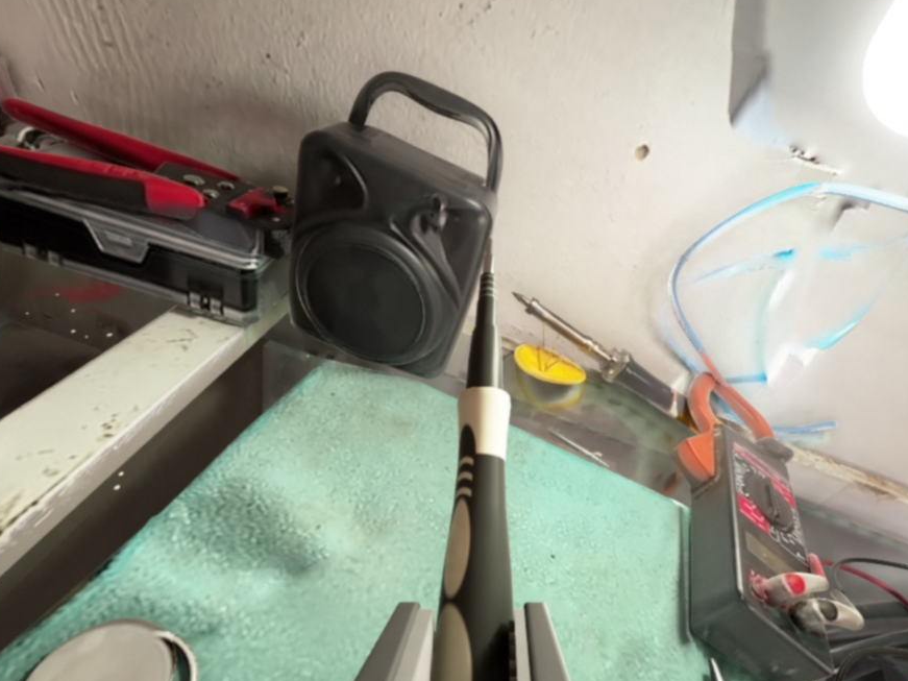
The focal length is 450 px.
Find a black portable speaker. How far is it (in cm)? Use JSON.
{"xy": [373, 276], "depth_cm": 24.9}
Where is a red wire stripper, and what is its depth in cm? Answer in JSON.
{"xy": [215, 207], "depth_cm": 25.5}
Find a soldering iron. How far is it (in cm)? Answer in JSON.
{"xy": [622, 363], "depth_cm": 33.9}
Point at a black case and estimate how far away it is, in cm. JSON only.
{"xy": [235, 293], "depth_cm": 27.4}
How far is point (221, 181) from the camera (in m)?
0.277
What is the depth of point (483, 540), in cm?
9.7
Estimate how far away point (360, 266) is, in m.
0.247
